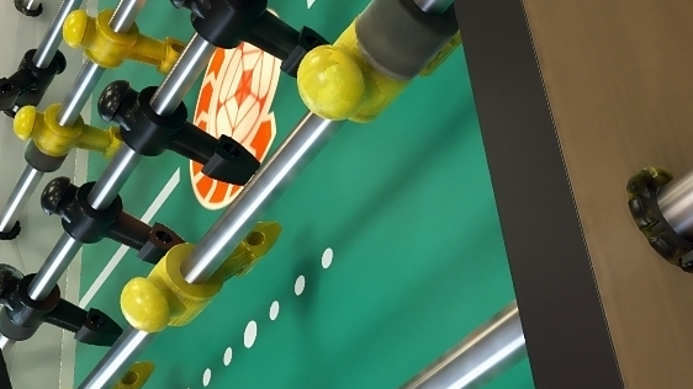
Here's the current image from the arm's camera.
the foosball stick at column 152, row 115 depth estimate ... 63.1 centimetres
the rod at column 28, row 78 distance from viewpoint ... 100.6 centimetres
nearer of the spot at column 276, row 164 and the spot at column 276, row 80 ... the spot at column 276, row 164
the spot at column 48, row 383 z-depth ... 91.4 centimetres
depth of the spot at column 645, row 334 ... 21.5 centimetres
